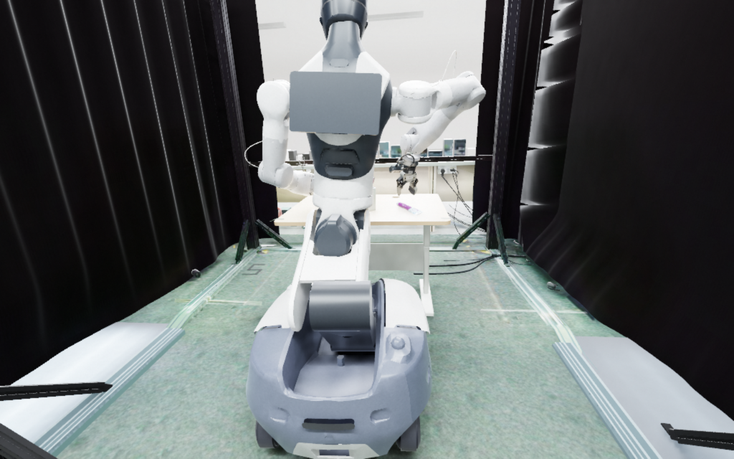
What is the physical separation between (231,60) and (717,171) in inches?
109.92

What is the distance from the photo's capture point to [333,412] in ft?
2.878

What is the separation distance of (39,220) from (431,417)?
1.814m

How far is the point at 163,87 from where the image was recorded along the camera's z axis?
210.6cm

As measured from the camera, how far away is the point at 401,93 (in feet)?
3.534

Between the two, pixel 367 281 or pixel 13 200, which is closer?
pixel 367 281

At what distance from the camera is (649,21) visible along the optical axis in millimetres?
1559

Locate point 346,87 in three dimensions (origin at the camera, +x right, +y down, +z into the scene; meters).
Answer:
(-0.060, -0.414, 0.959)

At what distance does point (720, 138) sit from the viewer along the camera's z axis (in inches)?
47.56

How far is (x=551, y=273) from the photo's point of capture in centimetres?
217.0

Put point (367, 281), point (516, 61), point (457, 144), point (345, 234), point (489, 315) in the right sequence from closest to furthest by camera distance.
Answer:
point (367, 281), point (345, 234), point (489, 315), point (516, 61), point (457, 144)

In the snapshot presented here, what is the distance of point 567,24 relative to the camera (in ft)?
7.360

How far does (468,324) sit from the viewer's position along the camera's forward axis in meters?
1.691

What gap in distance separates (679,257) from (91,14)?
291.0 centimetres

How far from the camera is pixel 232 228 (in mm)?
2898

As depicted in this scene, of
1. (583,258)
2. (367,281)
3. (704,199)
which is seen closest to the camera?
(367,281)

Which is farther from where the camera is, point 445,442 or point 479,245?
point 479,245

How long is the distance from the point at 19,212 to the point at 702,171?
2744 millimetres

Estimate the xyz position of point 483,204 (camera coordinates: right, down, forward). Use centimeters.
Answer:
(96.8, -21.2, 273.0)

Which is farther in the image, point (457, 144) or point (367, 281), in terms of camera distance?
point (457, 144)

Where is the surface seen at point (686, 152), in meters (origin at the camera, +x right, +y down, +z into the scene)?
(1.314, -0.317, 1.351)

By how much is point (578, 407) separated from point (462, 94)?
3.936 ft

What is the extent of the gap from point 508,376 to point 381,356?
708 mm
